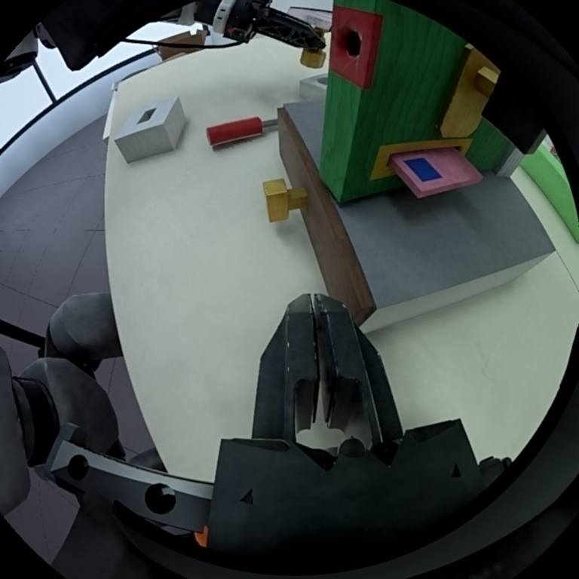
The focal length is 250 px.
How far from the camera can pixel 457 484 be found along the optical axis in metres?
0.020

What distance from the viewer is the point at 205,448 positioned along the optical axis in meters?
0.111

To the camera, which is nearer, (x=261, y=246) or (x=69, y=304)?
(x=261, y=246)

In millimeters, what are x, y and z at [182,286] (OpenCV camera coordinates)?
(-67, -2, 147)

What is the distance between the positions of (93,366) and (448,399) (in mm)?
404

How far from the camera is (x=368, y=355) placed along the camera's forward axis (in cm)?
6.9

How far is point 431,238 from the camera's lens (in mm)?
99

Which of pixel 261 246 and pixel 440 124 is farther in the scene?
pixel 261 246

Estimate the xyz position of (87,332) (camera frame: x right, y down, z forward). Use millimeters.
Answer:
(-255, 54, 242)

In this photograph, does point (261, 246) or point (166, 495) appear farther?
point (261, 246)

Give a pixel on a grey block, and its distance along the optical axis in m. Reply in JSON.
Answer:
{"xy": [151, 127], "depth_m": 0.172}

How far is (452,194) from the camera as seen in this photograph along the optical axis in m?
0.111

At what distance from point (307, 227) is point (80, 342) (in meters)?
0.299

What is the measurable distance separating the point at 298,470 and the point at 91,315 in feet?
1.146

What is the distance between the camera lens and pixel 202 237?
0.527 ft

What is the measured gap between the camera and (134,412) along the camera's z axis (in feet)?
2.526

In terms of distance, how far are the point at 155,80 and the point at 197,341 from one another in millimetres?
513

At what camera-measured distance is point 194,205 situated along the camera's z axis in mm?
173
